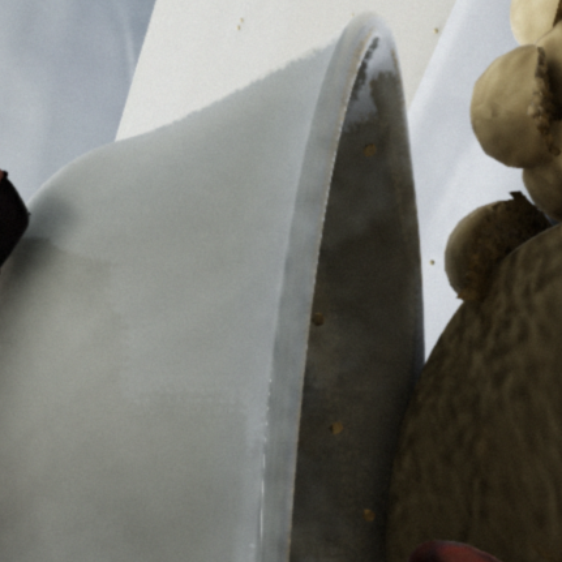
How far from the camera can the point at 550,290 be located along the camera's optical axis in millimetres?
154

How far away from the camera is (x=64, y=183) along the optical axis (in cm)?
11.0

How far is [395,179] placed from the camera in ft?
0.537

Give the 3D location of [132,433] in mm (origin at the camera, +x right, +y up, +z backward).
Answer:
(-13, -13, -80)

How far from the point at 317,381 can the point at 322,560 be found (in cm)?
3.4

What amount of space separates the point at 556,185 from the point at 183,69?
26.3cm

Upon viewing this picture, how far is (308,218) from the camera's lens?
3.05 inches

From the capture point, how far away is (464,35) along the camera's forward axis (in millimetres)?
203

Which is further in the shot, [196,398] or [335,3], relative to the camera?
[335,3]

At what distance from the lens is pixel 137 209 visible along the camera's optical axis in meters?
0.095

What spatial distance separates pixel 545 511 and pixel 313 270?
0.276 feet

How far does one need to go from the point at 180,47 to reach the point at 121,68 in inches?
7.68

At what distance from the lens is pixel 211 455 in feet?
0.241

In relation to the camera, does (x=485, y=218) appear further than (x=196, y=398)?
Yes

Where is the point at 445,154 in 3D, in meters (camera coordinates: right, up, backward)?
(0.036, 0.027, -0.211)

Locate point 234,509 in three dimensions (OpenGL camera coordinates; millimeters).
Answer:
(-4, -17, -71)

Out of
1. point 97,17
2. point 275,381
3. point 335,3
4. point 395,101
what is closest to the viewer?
point 275,381

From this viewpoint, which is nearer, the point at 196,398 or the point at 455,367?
the point at 196,398

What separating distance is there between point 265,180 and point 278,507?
30 mm

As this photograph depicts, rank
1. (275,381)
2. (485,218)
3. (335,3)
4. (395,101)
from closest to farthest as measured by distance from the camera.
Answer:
(275,381)
(395,101)
(485,218)
(335,3)

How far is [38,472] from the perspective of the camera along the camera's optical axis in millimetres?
86

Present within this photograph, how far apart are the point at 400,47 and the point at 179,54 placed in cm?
18.0

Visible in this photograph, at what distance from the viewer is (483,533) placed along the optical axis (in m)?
0.155
